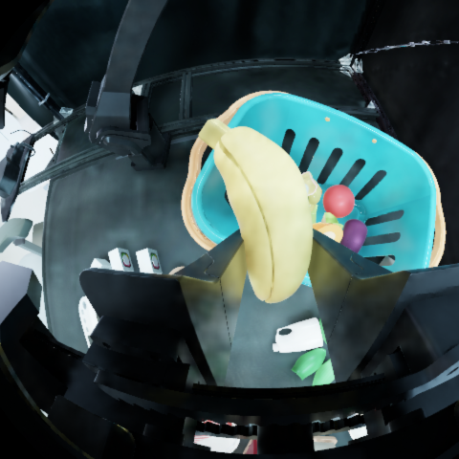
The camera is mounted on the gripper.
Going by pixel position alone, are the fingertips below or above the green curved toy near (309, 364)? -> above
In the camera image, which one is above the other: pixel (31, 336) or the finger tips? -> the finger tips
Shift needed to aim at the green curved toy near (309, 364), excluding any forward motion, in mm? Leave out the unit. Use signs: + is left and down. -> -65, 231
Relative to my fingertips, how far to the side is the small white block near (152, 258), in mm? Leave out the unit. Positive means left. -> 155
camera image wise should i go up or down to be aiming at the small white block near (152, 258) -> down
